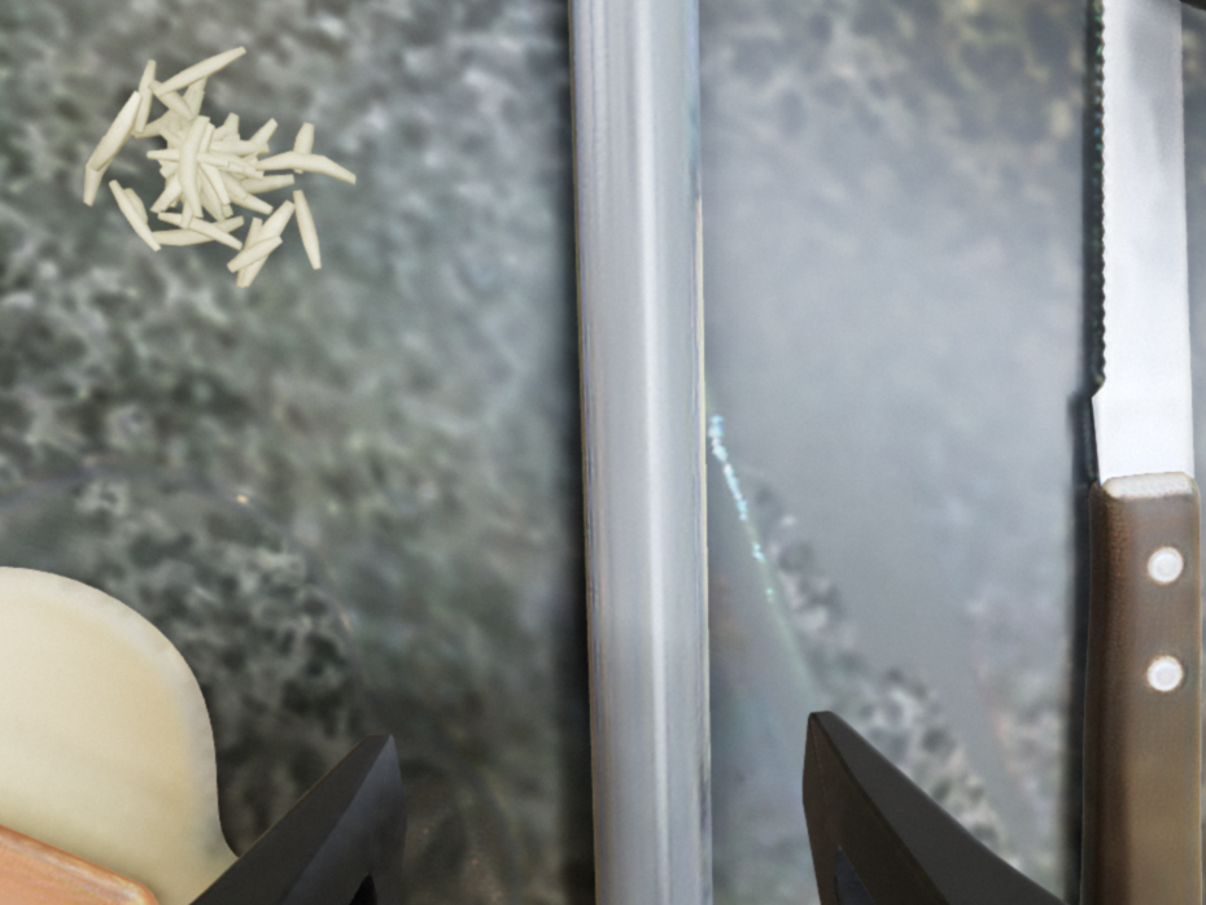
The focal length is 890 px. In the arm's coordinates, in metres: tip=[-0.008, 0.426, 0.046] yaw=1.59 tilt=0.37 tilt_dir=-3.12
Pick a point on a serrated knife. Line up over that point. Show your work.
Serrated knife: at (1143, 585)
Spot straight below the gripper: (604, 620)
Gap right in the image ≈ 0.107 m
Gap up in the image ≈ -0.001 m
Image right, in the arm's axes = (cos(yaw), sin(yaw)) = (cos(1.59), sin(1.59)) = (-0.019, 1.000)
Image up, in the arm's axes = (-sin(yaw), cos(yaw)) = (-1.000, -0.019)
Move = gap right * image right + gap up * image up = 0.107 * (-0.019, 1.000) + (-0.001) * (-1.000, -0.019) = (-0.001, 0.107) m
New position = tip + move = (-0.008, 0.426) + (-0.001, 0.107) = (-0.009, 0.533) m
Distance to move = sqrt((-0.001)^2 + 0.107^2) = 0.107 m
Lined up already (within 0.02 m)? 0.107 >= 0.02, so no
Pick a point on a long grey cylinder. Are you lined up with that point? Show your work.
Long grey cylinder: at (664, 673)
Spot straight below the gripper: (604, 620)
Gap right in the image ≈ 0.011 m
Gap up in the image ≈ -0.009 m
Image right, in the arm's axes = (cos(yaw), sin(yaw)) = (cos(1.59), sin(1.59)) = (-0.019, 1.000)
Image up, in the arm's axes = (-sin(yaw), cos(yaw)) = (-1.000, -0.019)
Move = gap right * image right + gap up * image up = 0.011 * (-0.019, 1.000) + (-0.009) * (-1.000, -0.019) = (0.009, 0.011) m
New position = tip + move = (-0.008, 0.426) + (0.009, 0.011) = (0.001, 0.437) m
Distance to move = sqrt(0.009^2 + 0.011^2) = 0.014 m
Lined up (within 0.02 m)? 0.014 < 0.02, so yes
